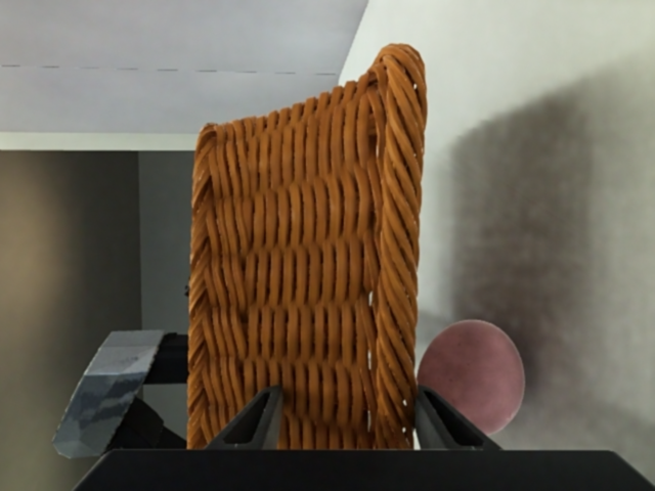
lens-to-orange-brown wicker basket seen at [306, 184] distance: 16.4 cm.
the point at [573, 328] ↔ the orange-brown wicker basket seen at [306, 184] distance: 14.6 cm.
farther from lens, the point at [229, 132] or the point at [163, 434]: The point at [163, 434].
depth of the point at [636, 361]: 16.7 cm.
the point at [42, 148] camera distance: 170.1 cm.
